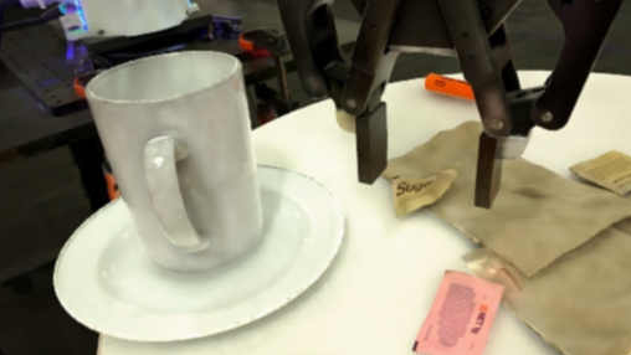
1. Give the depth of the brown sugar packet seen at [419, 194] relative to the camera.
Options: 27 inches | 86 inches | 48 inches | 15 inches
15 inches
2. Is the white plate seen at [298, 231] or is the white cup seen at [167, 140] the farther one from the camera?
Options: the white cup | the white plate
the white plate
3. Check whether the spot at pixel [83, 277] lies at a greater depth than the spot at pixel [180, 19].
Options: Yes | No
No
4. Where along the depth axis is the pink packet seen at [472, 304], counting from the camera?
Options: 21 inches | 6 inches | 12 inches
12 inches
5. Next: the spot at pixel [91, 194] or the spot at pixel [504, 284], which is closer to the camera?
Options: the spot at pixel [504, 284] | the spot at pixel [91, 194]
the spot at pixel [504, 284]
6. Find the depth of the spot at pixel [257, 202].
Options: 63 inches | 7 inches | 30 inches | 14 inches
14 inches
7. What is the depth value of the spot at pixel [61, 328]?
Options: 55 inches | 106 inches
55 inches
